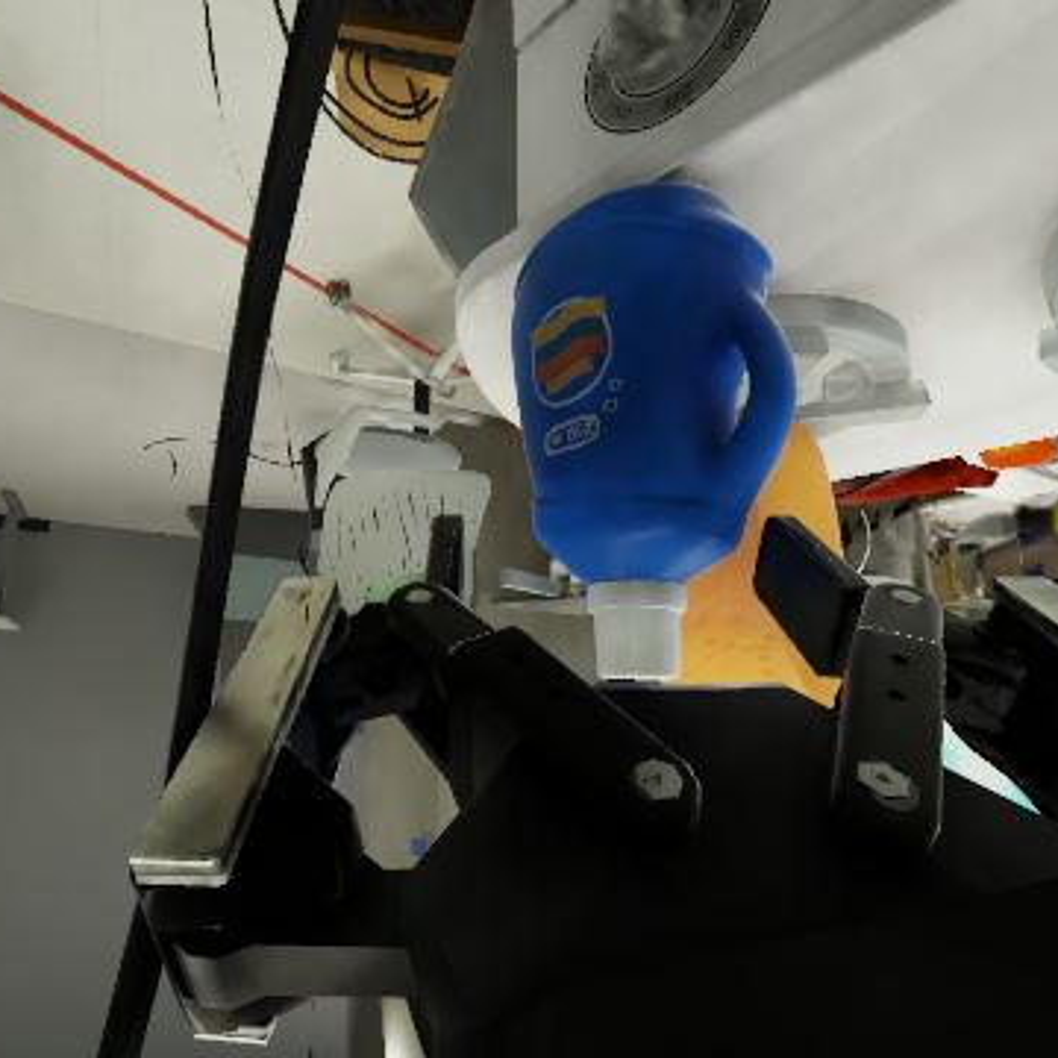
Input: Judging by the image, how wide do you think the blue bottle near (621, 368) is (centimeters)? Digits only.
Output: 7.1
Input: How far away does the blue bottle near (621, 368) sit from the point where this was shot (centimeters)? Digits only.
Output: 16.0
